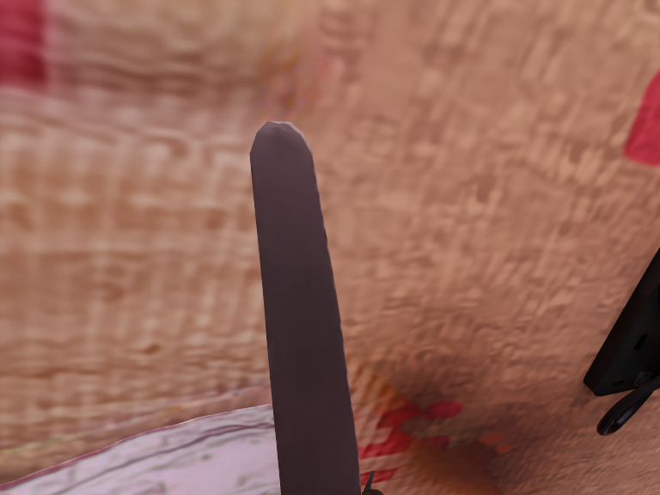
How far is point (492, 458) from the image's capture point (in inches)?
12.28

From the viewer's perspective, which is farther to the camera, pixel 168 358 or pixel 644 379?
pixel 644 379

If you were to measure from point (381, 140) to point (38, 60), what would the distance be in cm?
10.0

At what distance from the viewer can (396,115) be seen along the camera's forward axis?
152 mm

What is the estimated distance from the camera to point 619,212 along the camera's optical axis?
0.210 meters

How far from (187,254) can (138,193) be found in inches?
1.09

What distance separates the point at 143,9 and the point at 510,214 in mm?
153

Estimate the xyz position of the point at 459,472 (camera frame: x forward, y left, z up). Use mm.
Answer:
(309, -87, -152)

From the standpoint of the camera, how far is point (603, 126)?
18.0 cm

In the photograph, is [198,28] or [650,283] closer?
[198,28]

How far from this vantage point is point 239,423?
0.207 meters

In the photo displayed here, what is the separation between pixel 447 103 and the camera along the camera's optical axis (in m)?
0.155

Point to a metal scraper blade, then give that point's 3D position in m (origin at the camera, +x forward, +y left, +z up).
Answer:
[313,434], at (0.077, 0.003, -0.031)

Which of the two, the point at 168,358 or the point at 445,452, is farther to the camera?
the point at 445,452

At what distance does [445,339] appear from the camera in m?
0.227

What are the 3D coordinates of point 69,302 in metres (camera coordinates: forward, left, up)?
(0.158, 0.090, -0.019)

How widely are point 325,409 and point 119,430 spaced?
0.162 metres

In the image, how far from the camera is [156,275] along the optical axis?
0.534 feet
